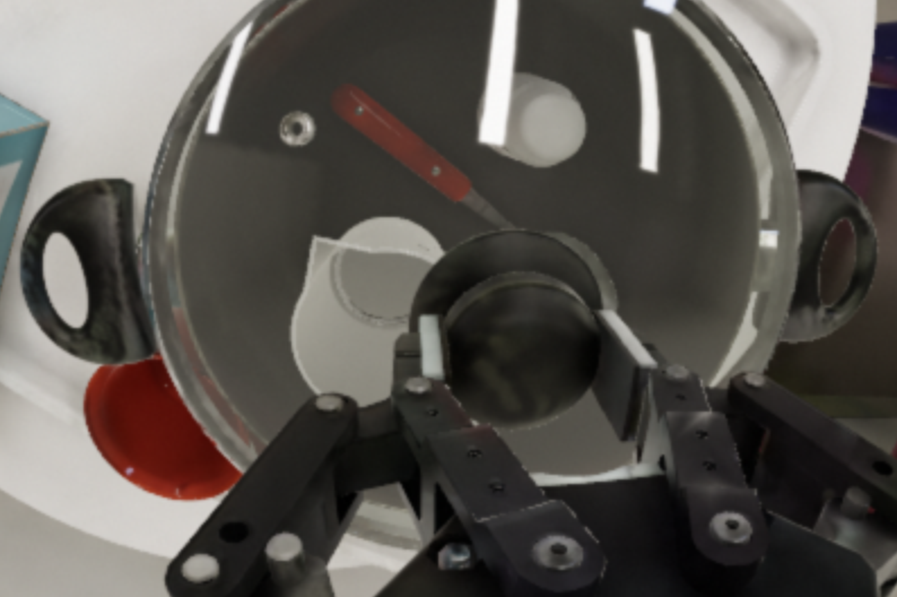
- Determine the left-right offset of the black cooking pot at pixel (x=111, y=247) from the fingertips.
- 14.8 cm to the left
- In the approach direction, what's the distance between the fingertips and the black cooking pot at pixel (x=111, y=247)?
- ~5.3 cm
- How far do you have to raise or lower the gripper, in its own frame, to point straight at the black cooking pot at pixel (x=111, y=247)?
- 1.2 cm up
